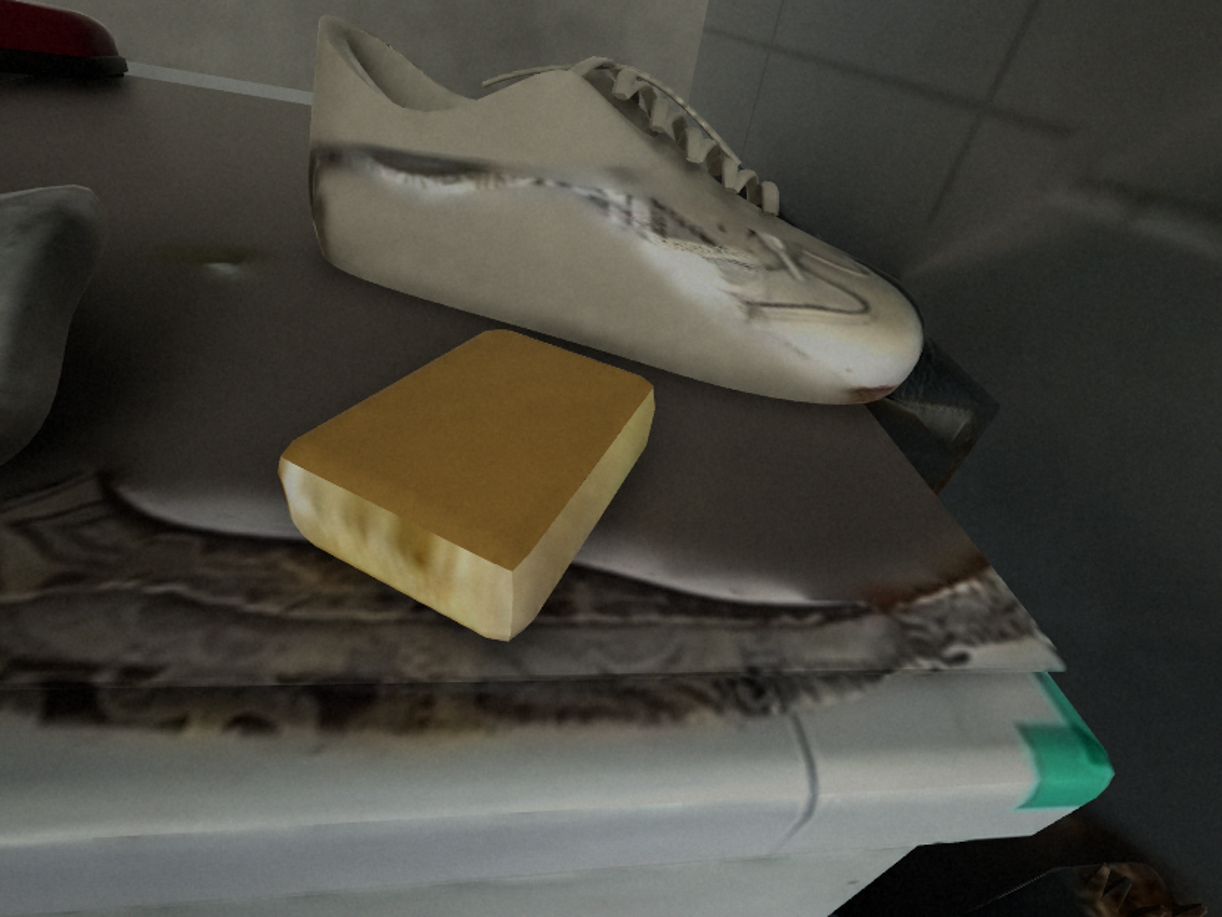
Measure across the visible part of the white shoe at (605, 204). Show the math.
Physical size ≈ 22.3 cm
Edges: (311, 118), (914, 296)
Size in the image = √((914 - 311)² + (296 - 118)²) = 629 px
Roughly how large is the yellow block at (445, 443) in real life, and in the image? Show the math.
Physical size ≈ 5.5 cm
Edges: (364, 400), (595, 524)
Size in the image = √((595 - 364)² + (524 - 400)²) = 262 px
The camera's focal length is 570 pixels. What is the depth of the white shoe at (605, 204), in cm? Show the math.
Depth = focal length · physical size / size in the image = 570 · 22.3 / 629 = 20.2 cm
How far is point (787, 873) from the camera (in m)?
0.13
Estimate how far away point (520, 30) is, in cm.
65.0
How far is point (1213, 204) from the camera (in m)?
0.17
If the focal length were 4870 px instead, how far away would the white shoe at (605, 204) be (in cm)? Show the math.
Depth = focal length · physical size / size in the image = 4870 · 22.3 / 629 = 172.7 cm
